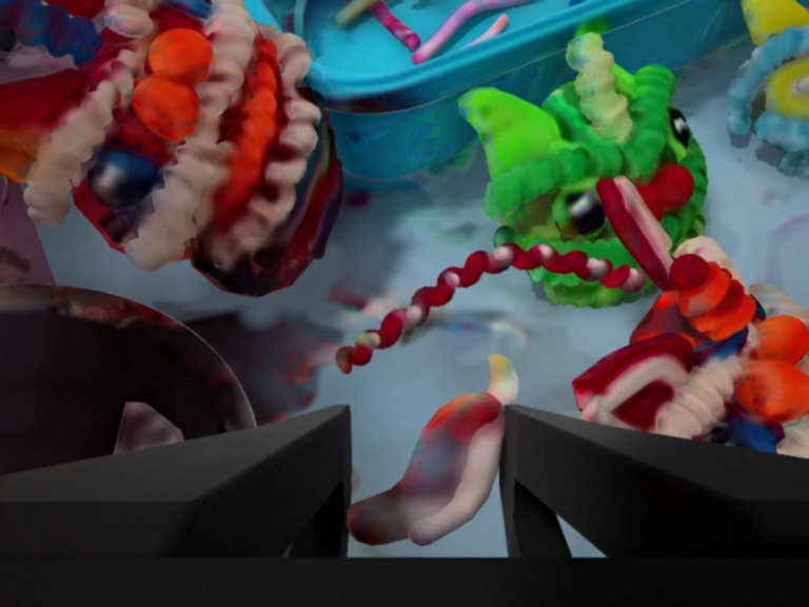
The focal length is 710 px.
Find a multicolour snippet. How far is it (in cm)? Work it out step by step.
Position in the image: (439, 501)
Endpoints: (381, 544), (516, 398)
Apparent size = sqrt((516 - 381)^2 + (544 - 398)^2) = 199 px
Physical size: about 3.1 cm
Distance = focal length * physical size / apparent size = 710 * 3.1 / 199 = 11.1 cm
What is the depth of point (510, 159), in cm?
24.6
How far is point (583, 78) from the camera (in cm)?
23.1
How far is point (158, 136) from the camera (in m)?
0.188
